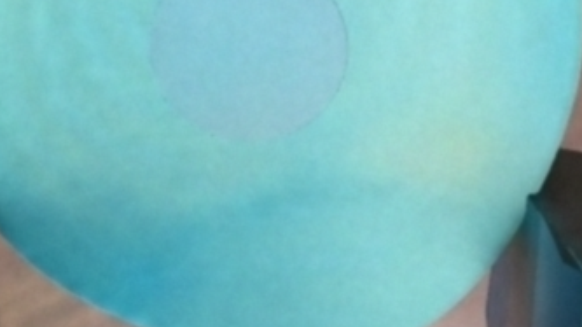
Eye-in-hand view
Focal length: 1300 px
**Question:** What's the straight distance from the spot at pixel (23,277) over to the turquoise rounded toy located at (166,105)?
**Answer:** 9.6 cm

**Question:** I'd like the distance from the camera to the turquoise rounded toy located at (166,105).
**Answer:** 11.9 cm

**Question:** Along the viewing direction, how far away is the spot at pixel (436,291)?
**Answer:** 12.6 cm

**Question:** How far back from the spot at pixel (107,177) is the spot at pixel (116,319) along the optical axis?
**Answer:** 8.8 cm

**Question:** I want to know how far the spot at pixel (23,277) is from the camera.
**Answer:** 20.7 cm

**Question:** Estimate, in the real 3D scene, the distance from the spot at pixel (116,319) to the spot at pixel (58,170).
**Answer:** 9.2 cm

